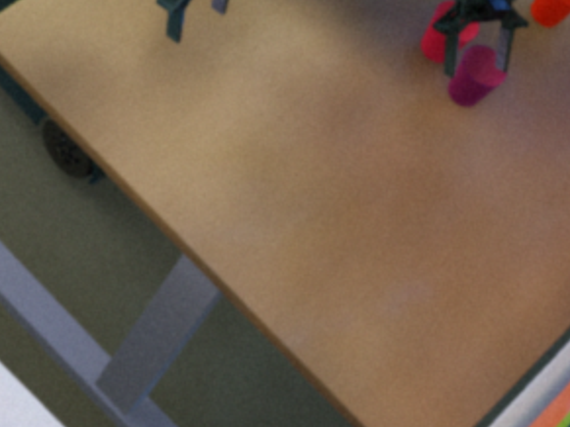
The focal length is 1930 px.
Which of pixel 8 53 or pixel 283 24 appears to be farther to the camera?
pixel 283 24

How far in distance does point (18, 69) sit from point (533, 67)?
0.88 m

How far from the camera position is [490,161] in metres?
3.05

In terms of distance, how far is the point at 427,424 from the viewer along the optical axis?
2.78 meters

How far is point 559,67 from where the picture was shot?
3.20 metres

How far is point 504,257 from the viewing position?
9.750 ft

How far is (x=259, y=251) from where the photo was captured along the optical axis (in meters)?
2.82

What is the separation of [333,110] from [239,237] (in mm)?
297

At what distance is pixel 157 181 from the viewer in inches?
110.73

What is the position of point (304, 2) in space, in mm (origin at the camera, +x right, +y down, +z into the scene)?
(31, -337, 3071)

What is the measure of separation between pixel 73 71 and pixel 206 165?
24.2cm

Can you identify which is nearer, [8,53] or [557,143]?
[8,53]

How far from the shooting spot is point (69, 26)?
2.89 m

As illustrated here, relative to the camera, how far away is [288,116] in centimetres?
295.3

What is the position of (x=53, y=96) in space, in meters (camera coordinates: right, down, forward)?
(-0.339, -0.171, 2.818)

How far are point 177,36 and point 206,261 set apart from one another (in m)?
0.33
